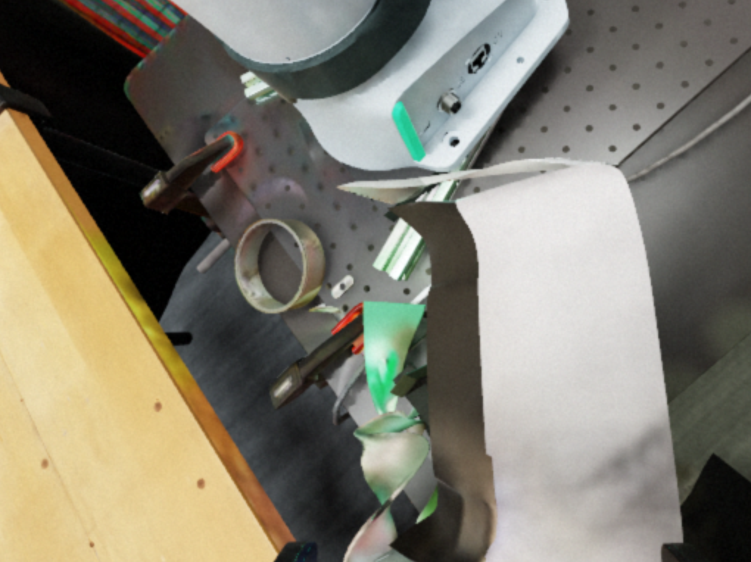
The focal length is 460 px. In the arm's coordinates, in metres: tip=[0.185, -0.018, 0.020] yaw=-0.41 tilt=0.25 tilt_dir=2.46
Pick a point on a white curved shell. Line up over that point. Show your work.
White curved shell: at (552, 289)
Going straight down, the gripper lands at: (495, 496)
Offset right in the picture ≈ 0.024 m
Offset up in the picture ≈ 0.074 m
Picture right, in the arm's axes = (cos(yaw), sin(yaw)) = (cos(-0.41), sin(-0.41)) = (0.917, -0.399)
Picture up, in the arm's axes = (-sin(yaw), cos(yaw)) = (0.399, 0.917)
Move = offset right × picture right + offset up × picture up = 0.024 × (0.917, -0.399) + 0.074 × (0.399, 0.917) = (0.052, 0.058) m
Target = tip + move = (0.185, -0.018) + (0.052, 0.058) = (0.237, 0.040) m
Distance to move = √(0.052² + 0.058²) = 0.078 m
Lined up to begin with (within 0.02 m)? 0.078 ≥ 0.02, so no
